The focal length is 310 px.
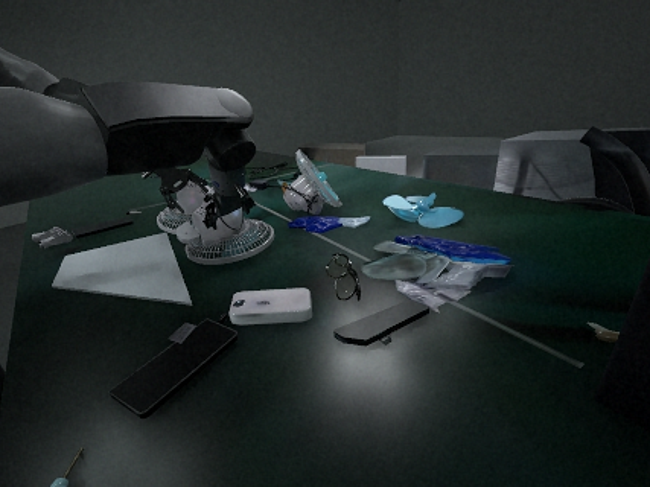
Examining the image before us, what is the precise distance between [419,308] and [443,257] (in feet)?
0.48

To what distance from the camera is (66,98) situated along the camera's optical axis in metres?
0.72

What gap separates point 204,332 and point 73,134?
1.040 feet

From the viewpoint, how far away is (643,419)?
31.3 cm

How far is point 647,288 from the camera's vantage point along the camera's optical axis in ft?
0.92

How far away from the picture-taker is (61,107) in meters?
0.26

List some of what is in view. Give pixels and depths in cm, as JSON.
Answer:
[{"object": "dark flat slab", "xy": [399, 317], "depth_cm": 47.3}, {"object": "crumpled white material", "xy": [433, 299], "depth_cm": 52.0}, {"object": "white power bank", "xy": [294, 306], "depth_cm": 49.8}, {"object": "white desk fan", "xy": [302, 190], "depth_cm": 94.1}, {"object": "white sheet", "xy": [152, 274], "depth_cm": 66.9}, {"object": "black phone", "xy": [174, 370], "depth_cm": 40.9}]

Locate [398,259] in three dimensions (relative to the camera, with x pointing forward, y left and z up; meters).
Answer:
(0.603, -0.138, -0.032)

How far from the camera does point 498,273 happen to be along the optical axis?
56.1 centimetres

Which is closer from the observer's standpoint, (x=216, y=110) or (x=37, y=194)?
(x=37, y=194)

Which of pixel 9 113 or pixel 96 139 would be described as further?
pixel 96 139

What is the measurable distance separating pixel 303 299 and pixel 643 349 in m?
0.39

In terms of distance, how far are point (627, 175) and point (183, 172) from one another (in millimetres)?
1153

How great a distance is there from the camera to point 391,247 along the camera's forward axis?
67.5 cm

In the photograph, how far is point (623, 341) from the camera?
0.31m

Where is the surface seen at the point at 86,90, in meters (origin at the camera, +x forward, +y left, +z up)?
(0.279, 0.220, 0.140)

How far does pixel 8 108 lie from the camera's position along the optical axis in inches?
8.95

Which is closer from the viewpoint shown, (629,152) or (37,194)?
(37,194)
